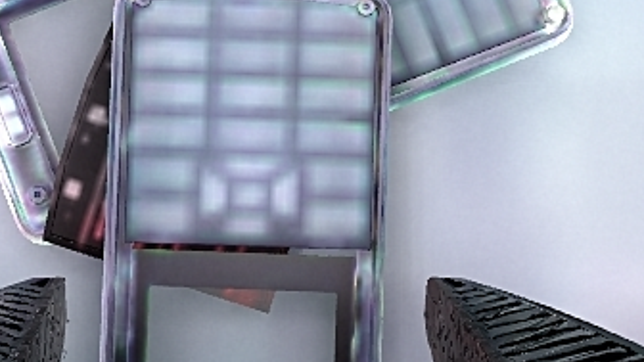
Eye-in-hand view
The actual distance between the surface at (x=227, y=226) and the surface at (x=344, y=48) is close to 0.043 m.
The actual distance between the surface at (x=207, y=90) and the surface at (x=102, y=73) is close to 0.022 m.
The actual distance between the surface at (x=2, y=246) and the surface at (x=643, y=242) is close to 0.134 m.
